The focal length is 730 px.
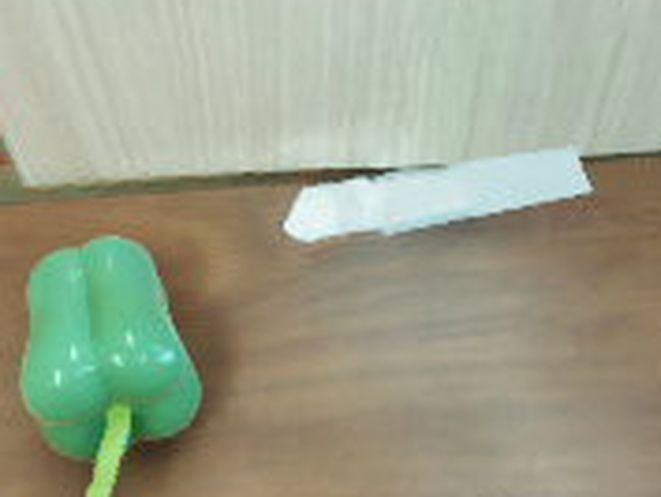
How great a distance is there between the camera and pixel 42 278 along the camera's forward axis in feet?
0.65

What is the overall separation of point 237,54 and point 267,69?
1.1 cm

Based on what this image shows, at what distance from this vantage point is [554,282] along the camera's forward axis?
0.24 m

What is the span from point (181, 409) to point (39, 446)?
50 millimetres

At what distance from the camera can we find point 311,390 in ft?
0.71

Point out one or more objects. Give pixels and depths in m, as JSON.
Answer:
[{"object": "green bell pepper", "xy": [102, 401], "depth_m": 0.182}]

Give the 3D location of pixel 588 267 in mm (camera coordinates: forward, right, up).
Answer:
(241, 80, -7)

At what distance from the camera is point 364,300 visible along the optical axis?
236mm

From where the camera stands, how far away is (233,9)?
0.728 feet

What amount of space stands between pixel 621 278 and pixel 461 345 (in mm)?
56

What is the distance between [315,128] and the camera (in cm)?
25.5

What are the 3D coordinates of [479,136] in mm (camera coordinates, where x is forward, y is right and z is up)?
(262, 50, 37)

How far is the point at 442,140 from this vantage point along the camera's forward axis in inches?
10.32

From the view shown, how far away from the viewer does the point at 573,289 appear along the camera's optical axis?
0.24m
